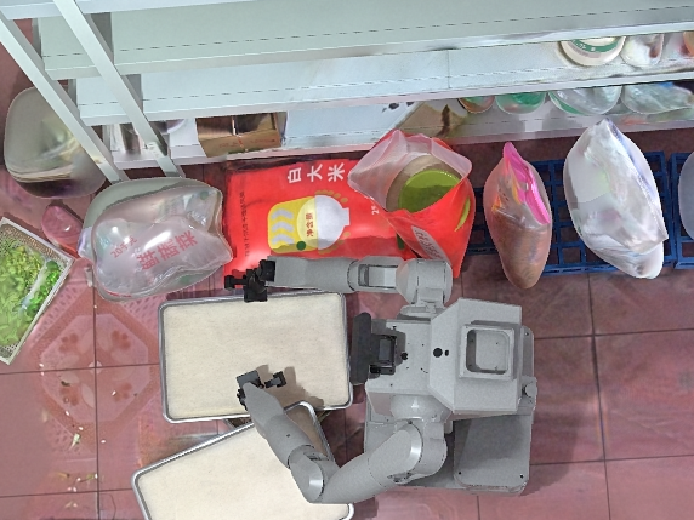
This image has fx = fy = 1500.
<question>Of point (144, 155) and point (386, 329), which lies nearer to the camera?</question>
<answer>point (386, 329)</answer>
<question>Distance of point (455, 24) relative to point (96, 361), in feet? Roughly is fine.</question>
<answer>6 feet</answer>
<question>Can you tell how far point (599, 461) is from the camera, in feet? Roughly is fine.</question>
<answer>16 feet</answer>
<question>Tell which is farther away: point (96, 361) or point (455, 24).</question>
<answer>point (96, 361)</answer>
